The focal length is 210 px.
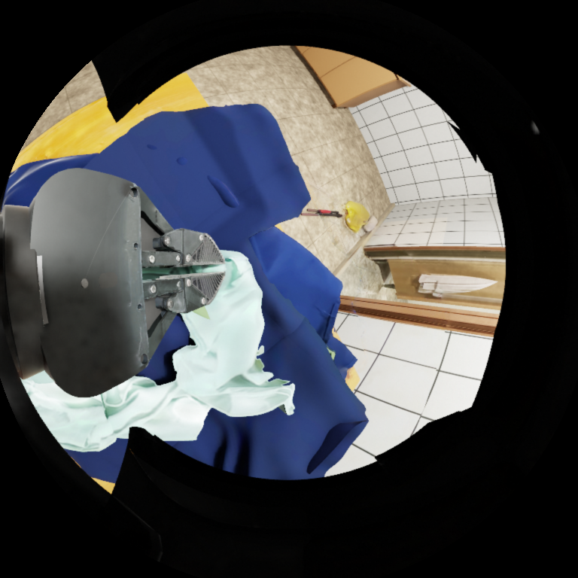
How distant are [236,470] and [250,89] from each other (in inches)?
78.32

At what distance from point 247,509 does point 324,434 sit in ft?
0.89

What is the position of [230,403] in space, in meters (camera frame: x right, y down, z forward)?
(-0.056, 0.110, 0.174)

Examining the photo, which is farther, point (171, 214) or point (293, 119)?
point (293, 119)

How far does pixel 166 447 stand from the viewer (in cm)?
1.0

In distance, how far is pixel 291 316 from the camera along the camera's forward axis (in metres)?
0.24

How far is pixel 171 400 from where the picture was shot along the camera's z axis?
6.33 inches

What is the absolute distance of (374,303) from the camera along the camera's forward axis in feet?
3.81

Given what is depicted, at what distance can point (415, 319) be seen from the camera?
3.114 ft

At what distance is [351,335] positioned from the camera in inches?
44.48

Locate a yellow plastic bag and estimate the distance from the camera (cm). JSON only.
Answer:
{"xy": [356, 216], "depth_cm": 179.1}

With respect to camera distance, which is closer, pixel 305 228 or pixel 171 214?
pixel 171 214

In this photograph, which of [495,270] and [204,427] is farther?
[495,270]

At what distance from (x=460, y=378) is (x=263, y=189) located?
3.110 feet

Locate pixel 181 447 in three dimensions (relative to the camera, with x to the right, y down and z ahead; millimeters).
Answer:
(-142, 208, 192)

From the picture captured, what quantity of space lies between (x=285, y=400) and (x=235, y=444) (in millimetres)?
114

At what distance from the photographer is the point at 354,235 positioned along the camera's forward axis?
1.90 m

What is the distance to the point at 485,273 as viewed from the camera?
3.884ft
